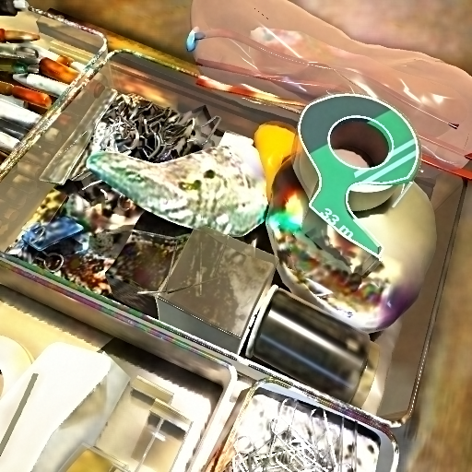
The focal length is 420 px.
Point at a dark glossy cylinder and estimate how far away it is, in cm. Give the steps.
Pixel: (306, 352)
Endpoints: (256, 318), (375, 375)
Size in pixels = √((375 − 256)² + (375 − 318)²) = 132 px
Physical size ≈ 5.9 cm
Distance from the camera = focal length × physical size ÷ size in pixels = 420 × 5.9 ÷ 132 = 18.8 cm
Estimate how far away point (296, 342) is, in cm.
19.1
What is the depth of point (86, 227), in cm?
24.9
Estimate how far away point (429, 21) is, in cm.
23.0
